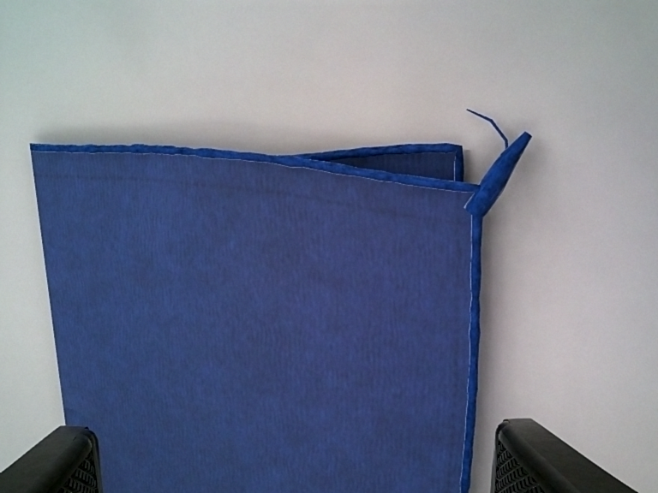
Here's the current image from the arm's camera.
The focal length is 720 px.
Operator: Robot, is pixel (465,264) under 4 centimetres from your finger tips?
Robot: No
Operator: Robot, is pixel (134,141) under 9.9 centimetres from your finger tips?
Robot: No
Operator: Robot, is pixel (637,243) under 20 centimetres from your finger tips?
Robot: Yes
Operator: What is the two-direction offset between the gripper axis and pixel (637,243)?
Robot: 7.8 centimetres right / 2.4 centimetres up
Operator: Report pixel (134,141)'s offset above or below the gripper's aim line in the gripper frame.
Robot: 3.9 centimetres up
